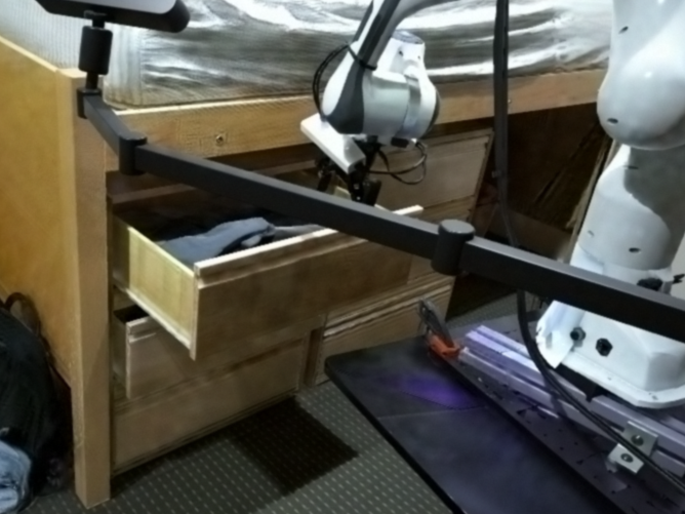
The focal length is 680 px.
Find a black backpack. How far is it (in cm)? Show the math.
Pixel: (14, 355)
Opposite edges: (19, 292), (29, 480)
Span in pixels = √((29 − 19)² + (480 − 292)²) = 188 px
Physical span ≈ 45.7 cm
Distance = focal length × physical span / span in pixels = 680 × 45.7 / 188 = 165.3 cm
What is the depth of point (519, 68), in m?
1.942
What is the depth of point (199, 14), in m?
1.271
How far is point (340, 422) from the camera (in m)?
2.008
